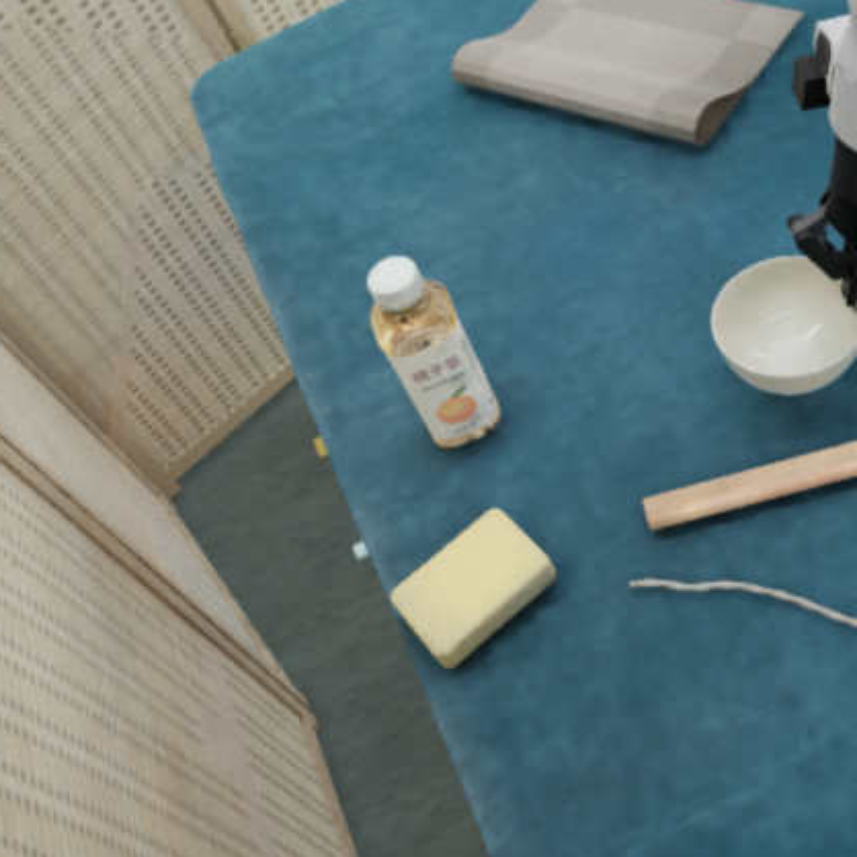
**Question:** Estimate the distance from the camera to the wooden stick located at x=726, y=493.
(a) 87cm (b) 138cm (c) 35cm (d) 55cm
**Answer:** a

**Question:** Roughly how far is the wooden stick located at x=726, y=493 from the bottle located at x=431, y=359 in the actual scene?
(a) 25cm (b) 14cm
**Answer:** a

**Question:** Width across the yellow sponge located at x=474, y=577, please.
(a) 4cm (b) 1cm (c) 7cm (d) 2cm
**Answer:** c

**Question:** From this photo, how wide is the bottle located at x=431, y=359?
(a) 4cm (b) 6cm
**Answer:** b

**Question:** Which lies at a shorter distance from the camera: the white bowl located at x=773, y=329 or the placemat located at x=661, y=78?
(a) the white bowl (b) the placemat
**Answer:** a

